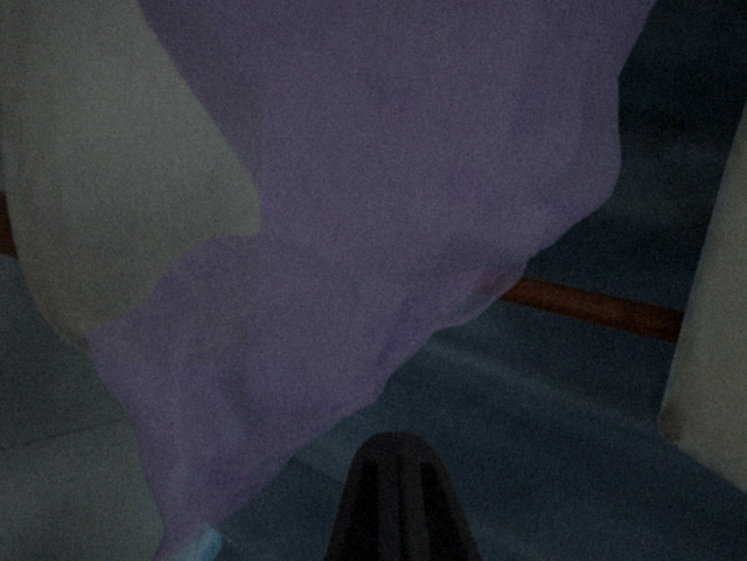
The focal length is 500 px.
Say how far the tool tip is from the purple trash bag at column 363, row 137.
A. 13.5 cm
B. 7.6 cm
A. 13.5 cm
Quick sanity check: is pixel column 705, row 437 closer than 40 cm to the end effector tips?
A. No
B. Yes
B. Yes
What two moves in the plane normal to the approach direction would put the TCP in line with pixel column 114, row 240?
A. left 8.3 cm, up 1.3 cm
B. right 8.3 cm, up 1.3 cm
A. left 8.3 cm, up 1.3 cm
